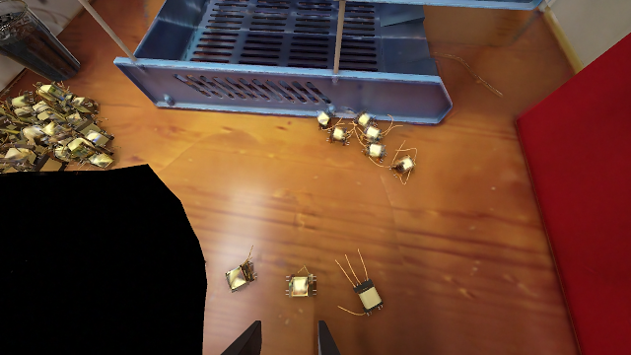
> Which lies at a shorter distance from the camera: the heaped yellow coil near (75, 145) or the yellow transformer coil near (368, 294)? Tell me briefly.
Looks like the yellow transformer coil.
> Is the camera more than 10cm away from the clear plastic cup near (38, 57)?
Yes
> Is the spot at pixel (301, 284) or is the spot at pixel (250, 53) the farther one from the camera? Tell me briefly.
Farther: the spot at pixel (250, 53)
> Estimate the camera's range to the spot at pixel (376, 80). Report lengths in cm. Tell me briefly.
Approximately 19.6cm.
